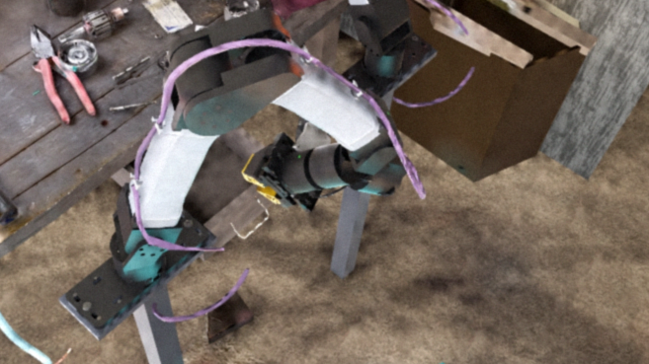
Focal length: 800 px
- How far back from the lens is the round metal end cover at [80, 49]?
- Around 1.29 m.
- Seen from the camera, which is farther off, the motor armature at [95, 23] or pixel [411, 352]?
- Pixel [411, 352].
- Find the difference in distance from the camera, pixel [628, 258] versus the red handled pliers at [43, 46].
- Around 0.74 m.
